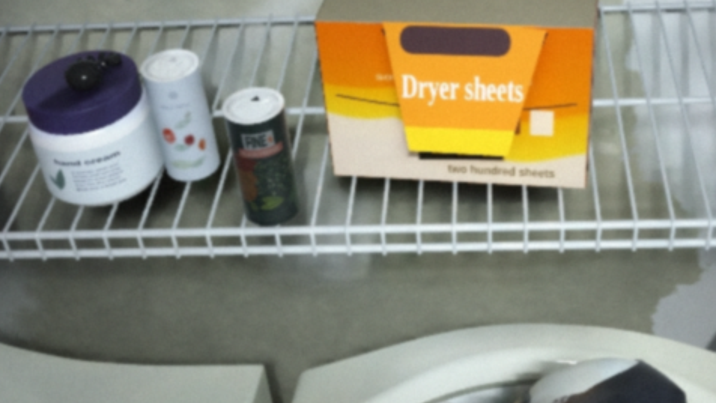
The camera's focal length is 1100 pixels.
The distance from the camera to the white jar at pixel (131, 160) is 0.81 metres.
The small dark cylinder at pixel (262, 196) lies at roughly 0.77 metres from the camera.
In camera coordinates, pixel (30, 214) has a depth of 1.24 metres.
